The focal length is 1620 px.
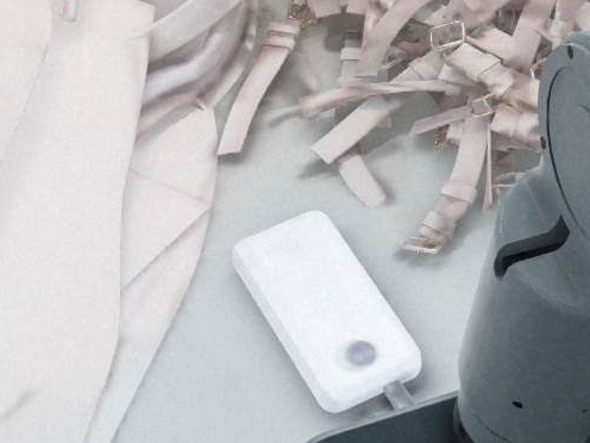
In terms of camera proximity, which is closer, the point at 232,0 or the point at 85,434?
the point at 85,434

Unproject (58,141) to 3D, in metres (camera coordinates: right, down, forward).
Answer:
(-0.166, -0.057, 1.152)

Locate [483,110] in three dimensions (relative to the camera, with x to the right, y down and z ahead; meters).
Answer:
(0.132, -0.078, 1.138)

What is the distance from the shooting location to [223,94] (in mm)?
1222

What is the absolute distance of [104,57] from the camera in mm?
1180

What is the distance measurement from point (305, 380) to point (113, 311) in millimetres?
142

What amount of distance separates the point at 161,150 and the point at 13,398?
9.13 inches

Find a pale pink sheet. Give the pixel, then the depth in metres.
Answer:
[149,312], 1.091 metres

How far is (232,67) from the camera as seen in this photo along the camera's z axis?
1.231 m

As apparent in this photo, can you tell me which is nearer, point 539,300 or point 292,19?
point 539,300

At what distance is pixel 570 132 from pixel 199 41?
0.825 metres

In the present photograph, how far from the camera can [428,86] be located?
115.9 cm

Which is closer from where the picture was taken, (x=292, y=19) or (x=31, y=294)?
(x=31, y=294)

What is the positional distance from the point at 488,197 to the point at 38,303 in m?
0.312

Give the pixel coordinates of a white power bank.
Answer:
(361, 353)

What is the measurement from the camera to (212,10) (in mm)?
1201

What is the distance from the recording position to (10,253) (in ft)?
3.656

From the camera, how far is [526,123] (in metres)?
1.112

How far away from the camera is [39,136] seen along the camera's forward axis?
1.152 metres
